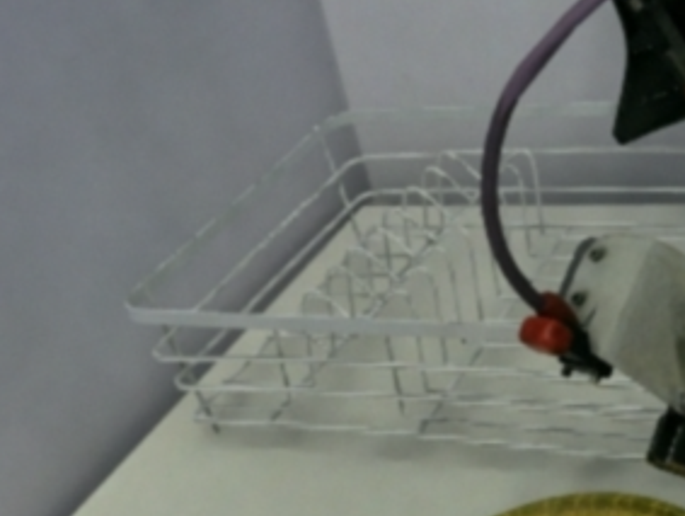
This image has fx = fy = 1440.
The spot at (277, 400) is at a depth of 1.02 metres.
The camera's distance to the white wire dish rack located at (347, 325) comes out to 0.85 metres.
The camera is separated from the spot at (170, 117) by 1.07 metres.
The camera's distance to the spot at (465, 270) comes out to 1.13 metres.
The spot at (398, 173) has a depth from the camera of 1.31 metres.
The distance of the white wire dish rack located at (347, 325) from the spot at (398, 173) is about 0.48 metres.
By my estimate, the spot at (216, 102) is 1.12 metres from the camera.
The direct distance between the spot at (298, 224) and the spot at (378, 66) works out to 0.16 metres.
